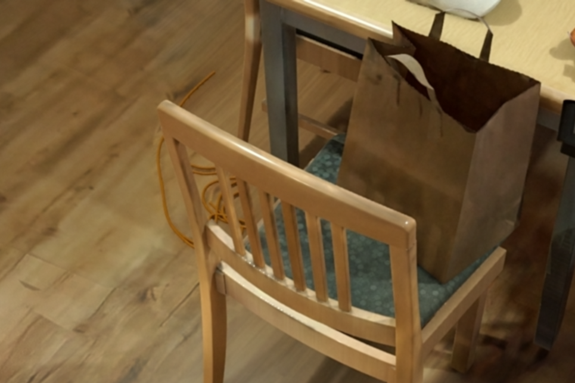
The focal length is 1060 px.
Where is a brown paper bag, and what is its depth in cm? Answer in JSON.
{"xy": [424, 152], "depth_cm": 179.2}
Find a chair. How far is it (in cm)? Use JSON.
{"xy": [366, 276], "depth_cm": 196.0}
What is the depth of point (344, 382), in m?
2.363
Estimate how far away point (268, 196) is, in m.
1.631
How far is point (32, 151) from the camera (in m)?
2.861
